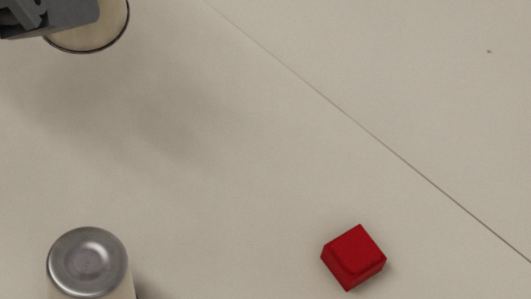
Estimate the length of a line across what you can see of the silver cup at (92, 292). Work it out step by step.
True span ≈ 5.4 cm
Endpoints: (46, 292), (135, 292)
Apparent span = 135 - 46 = 89 px
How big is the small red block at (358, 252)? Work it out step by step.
True span ≈ 3.7 cm
Endpoints: (332, 273), (374, 241)
Apparent span = sqrt((374 - 332)^2 + (273 - 241)^2) = 53 px
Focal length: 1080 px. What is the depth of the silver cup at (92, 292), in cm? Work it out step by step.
Distance = focal length * true span / apparent span = 1080 * 5.4 / 89 = 65.5 cm
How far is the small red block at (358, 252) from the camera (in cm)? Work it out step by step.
Distance = focal length * true span / apparent span = 1080 * 3.7 / 53 = 75.4 cm
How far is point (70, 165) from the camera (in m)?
0.749
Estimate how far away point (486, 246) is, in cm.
77.1
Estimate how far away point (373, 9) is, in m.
0.859
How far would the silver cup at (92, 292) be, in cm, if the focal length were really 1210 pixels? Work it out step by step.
Distance = focal length * true span / apparent span = 1210 * 5.4 / 89 = 73.4 cm
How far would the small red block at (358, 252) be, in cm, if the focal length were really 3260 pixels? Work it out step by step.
Distance = focal length * true span / apparent span = 3260 * 3.7 / 53 = 227.6 cm
